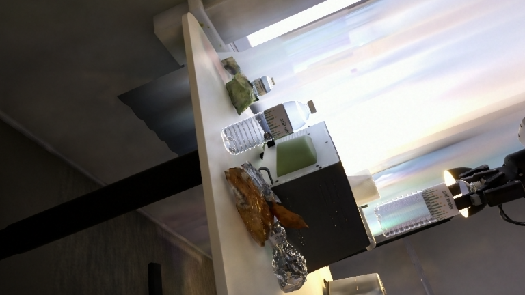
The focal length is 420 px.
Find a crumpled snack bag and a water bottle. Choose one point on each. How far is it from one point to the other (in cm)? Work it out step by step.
Crumpled snack bag: pixel (243, 179), depth ≈ 75.8 cm
Water bottle: pixel (414, 205), depth ≈ 76.7 cm
Gap in the image plane ≈ 31.5 cm
Depth gap = 76.7 − 75.8 = 0.9 cm
Total distance = √(gap in the image plane² + depth gap²) = √(31.5² + 0.9²) = 31.5 cm
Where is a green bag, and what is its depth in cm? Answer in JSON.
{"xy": [238, 95], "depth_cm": 108.2}
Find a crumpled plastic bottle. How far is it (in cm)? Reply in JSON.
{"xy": [295, 268], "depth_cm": 83.1}
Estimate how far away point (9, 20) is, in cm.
111.0
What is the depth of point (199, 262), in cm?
241.7
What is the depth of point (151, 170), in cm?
88.5
